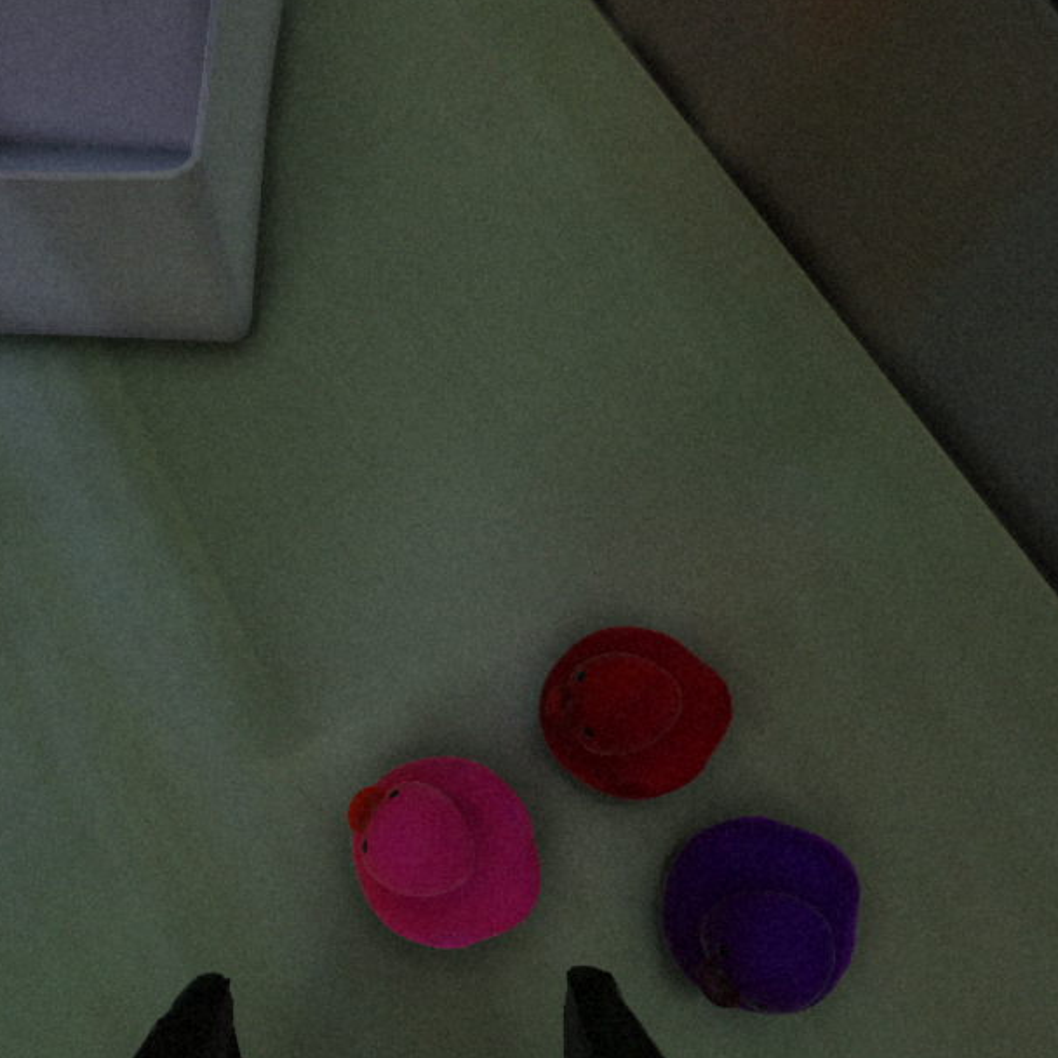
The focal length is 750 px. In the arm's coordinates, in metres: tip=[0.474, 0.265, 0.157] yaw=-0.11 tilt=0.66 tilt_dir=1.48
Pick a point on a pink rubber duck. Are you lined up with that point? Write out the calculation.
Pink rubber duck: pixel (421, 818)
Going straight down, the gripper lands at: (410, 887)
Gap right in the picture ≈ 0.003 m
Gap up in the picture ≈ 0.015 m
Picture right, in the arm's axes = (cos(yaw), sin(yaw)) = (cos(-0.11), sin(-0.11)) = (0.994, -0.110)
Picture up, in the arm's axes = (-sin(yaw), cos(yaw)) = (0.110, 0.994)
Move = gap right × picture right + gap up × picture up = 0.003 × (0.994, -0.110) + 0.015 × (0.110, 0.994) = (0.005, 0.015) m
Goal = tip + move = (0.474, 0.265) + (0.005, 0.015) = (0.479, 0.280) m
Length of the move = √(0.005² + 0.015²) = 0.016 m
Lined up (within 0.02 m)? 0.016 < 0.02, so yes
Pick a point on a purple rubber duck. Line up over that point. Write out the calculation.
Purple rubber duck: pixel (787, 926)
Going straight down, the gripper lands at: (410, 887)
Gap right in the picture ≈ 0.086 m
Gap up in the picture ≈ -0.009 m
Picture right, in the arm's axes = (cos(yaw), sin(yaw)) = (cos(-0.11), sin(-0.11)) = (0.994, -0.110)
Picture up, in the arm's axes = (-sin(yaw), cos(yaw)) = (0.110, 0.994)
Move = gap right × picture right + gap up × picture up = 0.086 × (0.994, -0.110) + (-0.009) × (0.110, 0.994) = (0.084, -0.018) m
Goal = tip + move = (0.474, 0.265) + (0.084, -0.018) = (0.558, 0.247) m
Length of the move = √(0.084² + (-0.018)²) = 0.086 m
Lined up to begin with (within 0.02 m)? 0.086 ≥ 0.02, so no
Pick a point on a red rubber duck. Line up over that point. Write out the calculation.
Red rubber duck: pixel (646, 717)
Going straight down, the gripper lands at: (410, 887)
Gap right in the picture ≈ 0.057 m
Gap up in the picture ≈ 0.039 m
Picture right, in the arm's axes = (cos(yaw), sin(yaw)) = (cos(-0.11), sin(-0.11)) = (0.994, -0.110)
Picture up, in the arm's axes = (-sin(yaw), cos(yaw)) = (0.110, 0.994)
Move = gap right × picture right + gap up × picture up = 0.057 × (0.994, -0.110) + 0.039 × (0.110, 0.994) = (0.061, 0.032) m
Goal = tip + move = (0.474, 0.265) + (0.061, 0.032) = (0.535, 0.297) m
Length of the move = √(0.061² + 0.032²) = 0.069 m
Lined up to begin with (within 0.02 m)? 0.069 ≥ 0.02, so no
